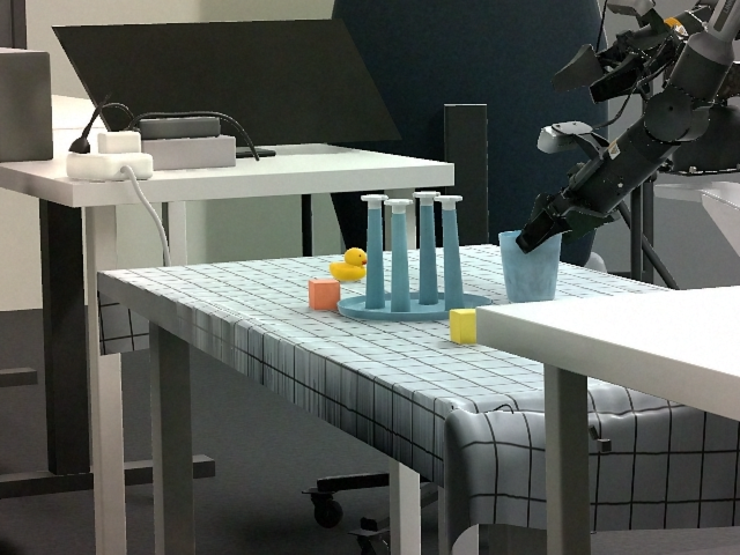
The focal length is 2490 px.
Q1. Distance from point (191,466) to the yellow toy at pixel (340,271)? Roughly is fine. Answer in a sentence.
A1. The segment joining the yellow toy at pixel (340,271) and point (191,466) has a length of 0.4 metres.

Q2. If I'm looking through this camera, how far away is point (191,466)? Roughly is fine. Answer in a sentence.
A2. Point (191,466) has a depth from the camera of 3.4 metres.

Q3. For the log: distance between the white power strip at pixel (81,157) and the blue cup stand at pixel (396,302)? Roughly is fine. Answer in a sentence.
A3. The real-world distance between the white power strip at pixel (81,157) and the blue cup stand at pixel (396,302) is approximately 0.9 metres.

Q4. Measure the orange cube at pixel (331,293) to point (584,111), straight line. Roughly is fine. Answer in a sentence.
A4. In the real scene, the orange cube at pixel (331,293) and point (584,111) are separated by 1.3 metres, point to point.

